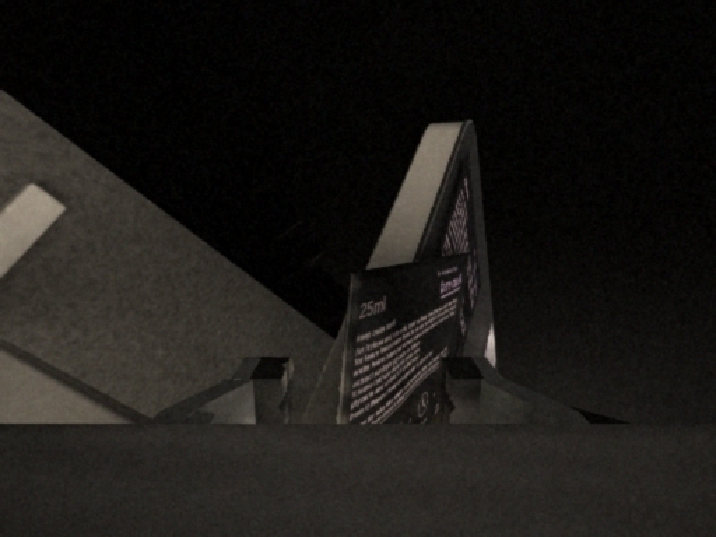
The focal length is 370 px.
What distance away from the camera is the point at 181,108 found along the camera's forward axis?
0.820 m

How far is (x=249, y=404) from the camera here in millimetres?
103

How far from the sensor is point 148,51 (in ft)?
2.372

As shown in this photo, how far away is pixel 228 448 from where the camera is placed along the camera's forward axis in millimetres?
63

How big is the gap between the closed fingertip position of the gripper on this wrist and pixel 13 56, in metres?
0.853

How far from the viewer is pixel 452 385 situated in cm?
10.4

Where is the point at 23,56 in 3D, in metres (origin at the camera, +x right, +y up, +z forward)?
(-0.567, 0.358, 0.618)

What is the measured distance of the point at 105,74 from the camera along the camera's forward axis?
70.3cm

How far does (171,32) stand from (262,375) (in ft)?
2.847

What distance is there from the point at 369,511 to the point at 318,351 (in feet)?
5.422

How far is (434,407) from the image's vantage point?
210 mm

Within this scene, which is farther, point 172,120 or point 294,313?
point 294,313

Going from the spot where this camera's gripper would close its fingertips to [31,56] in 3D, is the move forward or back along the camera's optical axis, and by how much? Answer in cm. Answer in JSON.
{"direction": "forward", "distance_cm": 50.0}

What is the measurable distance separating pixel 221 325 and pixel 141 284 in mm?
296

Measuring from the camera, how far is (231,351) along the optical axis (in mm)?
1191

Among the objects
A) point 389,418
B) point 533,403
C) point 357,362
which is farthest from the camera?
point 389,418

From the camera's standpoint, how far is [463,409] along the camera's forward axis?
0.105 metres

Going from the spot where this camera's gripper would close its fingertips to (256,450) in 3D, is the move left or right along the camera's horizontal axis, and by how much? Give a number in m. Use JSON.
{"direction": "left", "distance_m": 0.020}

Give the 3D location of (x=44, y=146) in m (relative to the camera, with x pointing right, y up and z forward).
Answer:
(-0.598, 0.233, 0.696)

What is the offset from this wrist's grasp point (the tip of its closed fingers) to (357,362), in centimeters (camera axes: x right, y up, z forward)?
(-0.3, 0.4, -0.1)

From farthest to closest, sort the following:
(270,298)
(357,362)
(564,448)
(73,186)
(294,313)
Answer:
(294,313)
(270,298)
(73,186)
(357,362)
(564,448)

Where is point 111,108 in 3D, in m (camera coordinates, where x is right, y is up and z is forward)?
(-0.502, 0.326, 0.743)

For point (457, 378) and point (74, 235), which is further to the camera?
point (74, 235)

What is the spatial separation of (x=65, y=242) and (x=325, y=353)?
115.5cm

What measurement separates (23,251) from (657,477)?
900 mm

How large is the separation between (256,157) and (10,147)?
46.6 cm

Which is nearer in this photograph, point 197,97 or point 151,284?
point 197,97
